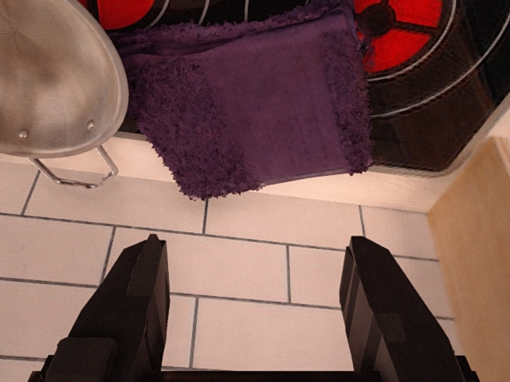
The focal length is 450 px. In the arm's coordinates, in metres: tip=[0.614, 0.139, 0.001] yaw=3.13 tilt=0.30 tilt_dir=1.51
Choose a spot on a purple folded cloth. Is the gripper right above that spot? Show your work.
Purple folded cloth: pixel (205, 87)
Going straight down, the gripper lands at: (258, 82)
Error right in the picture ≈ -0.022 m
Error up in the picture ≈ -0.002 m
Picture right, in the arm's axes = (cos(yaw), sin(yaw)) = (cos(3.13), sin(3.13)) = (-1.000, 0.012)
Picture up, in the arm's axes = (-sin(yaw), cos(yaw)) = (-0.012, -1.000)
Move = error right × picture right + error up × picture up = -0.022 × (-1.000, 0.012) + (-0.002) × (-0.012, -1.000) = (0.022, 0.002) m
Goal = tip + move = (0.614, 0.139) + (0.022, 0.002) = (0.636, 0.141) m
Length of the move = √(0.022² + 0.002²) = 0.022 m
Lined up (within 0.02 m)? 0.022 ≥ 0.02, so no
